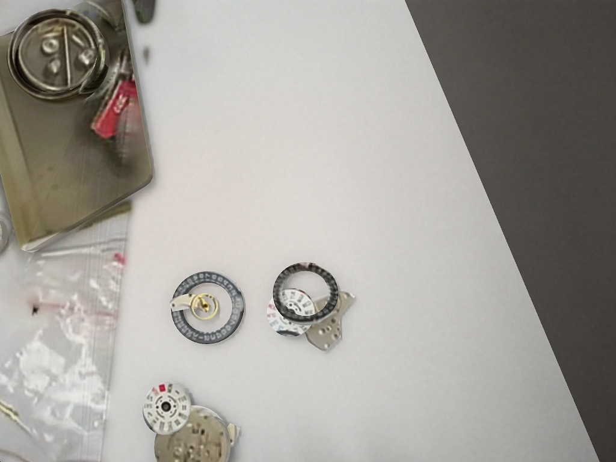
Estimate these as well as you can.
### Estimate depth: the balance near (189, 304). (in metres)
It's about 0.218 metres away.

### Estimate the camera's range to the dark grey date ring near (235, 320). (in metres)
0.220 metres or so.

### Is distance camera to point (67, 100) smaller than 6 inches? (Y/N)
N

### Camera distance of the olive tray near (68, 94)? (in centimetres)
22.0 centimetres from the camera.

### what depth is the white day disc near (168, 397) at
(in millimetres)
215 millimetres.

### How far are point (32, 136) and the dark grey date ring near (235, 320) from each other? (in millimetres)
They're about 100 millimetres apart.

